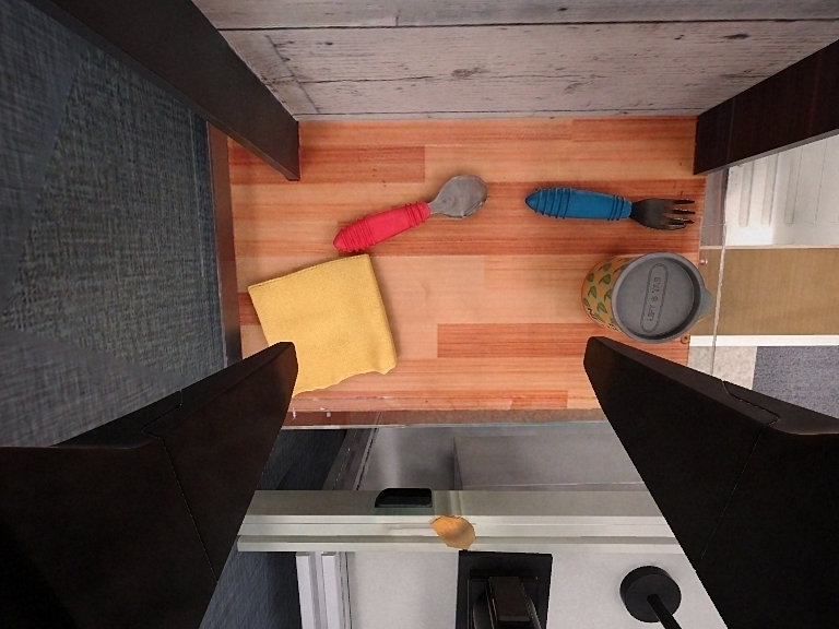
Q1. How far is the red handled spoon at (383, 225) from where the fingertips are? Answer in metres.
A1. About 0.215 metres

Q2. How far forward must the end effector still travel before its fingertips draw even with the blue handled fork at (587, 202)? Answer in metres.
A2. About 0.205 metres

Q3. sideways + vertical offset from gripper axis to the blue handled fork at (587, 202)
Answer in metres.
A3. 0.130 metres to the right, then 0.019 metres up

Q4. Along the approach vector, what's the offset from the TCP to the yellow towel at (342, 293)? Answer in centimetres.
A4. About 19.6 centimetres

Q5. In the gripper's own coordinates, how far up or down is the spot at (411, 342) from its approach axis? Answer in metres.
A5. 0.101 metres down

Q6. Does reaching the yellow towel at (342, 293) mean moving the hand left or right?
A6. Left

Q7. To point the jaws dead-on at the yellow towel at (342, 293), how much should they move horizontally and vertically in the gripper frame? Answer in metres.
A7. 0.068 metres to the left, then 0.054 metres down

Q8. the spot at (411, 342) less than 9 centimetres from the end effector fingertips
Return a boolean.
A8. False

